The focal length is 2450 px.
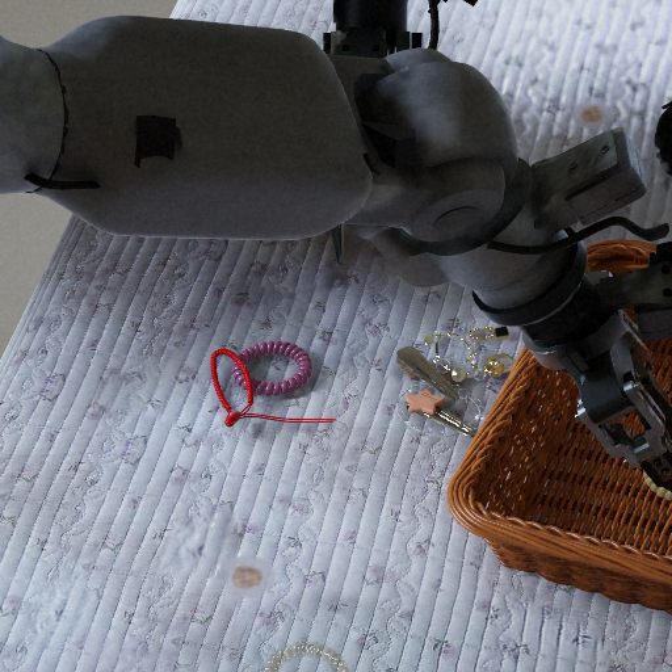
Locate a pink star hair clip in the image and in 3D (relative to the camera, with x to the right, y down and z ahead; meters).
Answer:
(437, 414), at (0.068, 0.052, 1.636)

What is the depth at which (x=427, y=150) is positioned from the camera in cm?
129.9

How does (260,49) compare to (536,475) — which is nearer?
(260,49)

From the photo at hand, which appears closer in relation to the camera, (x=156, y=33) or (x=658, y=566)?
(x=156, y=33)

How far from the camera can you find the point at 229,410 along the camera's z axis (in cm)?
165.1

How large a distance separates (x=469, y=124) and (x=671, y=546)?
36.2 centimetres

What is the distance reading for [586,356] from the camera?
1409mm

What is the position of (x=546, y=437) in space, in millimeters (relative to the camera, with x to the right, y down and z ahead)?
(138, 66, 1602)

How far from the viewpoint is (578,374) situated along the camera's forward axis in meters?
1.426

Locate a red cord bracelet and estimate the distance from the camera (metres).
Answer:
(230, 421), 1.620 metres

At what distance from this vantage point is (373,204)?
129.1 centimetres

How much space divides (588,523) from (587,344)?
18.1 centimetres

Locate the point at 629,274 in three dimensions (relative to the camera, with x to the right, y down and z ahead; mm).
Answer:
(170, -35, 1421)

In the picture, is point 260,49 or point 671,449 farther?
point 671,449

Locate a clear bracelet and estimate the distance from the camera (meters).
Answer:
(432, 435), 1.625 meters

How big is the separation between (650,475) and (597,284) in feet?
0.413

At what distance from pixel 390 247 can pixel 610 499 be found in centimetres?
28.8

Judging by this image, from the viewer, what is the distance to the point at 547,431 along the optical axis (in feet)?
5.266

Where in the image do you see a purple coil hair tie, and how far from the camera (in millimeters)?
(295, 383), 1672 millimeters

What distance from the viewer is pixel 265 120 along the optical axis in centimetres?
123.2

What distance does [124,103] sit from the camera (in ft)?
3.899
